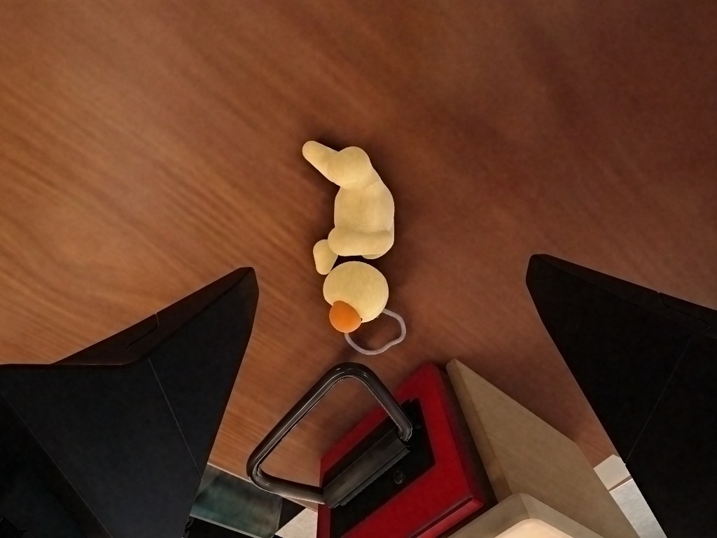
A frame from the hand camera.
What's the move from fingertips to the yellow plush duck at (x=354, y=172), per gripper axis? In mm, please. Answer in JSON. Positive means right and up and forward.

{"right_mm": -12, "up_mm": 22, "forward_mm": 46}

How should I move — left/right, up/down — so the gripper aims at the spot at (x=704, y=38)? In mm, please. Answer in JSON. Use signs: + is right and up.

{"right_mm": 141, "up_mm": 70}

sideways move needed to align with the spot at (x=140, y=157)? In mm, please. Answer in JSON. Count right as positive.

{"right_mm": -112}

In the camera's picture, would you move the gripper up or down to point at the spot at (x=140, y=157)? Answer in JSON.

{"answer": "up"}

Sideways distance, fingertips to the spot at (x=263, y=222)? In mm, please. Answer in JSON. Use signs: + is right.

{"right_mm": -59}

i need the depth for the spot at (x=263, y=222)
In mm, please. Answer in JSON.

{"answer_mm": 182}

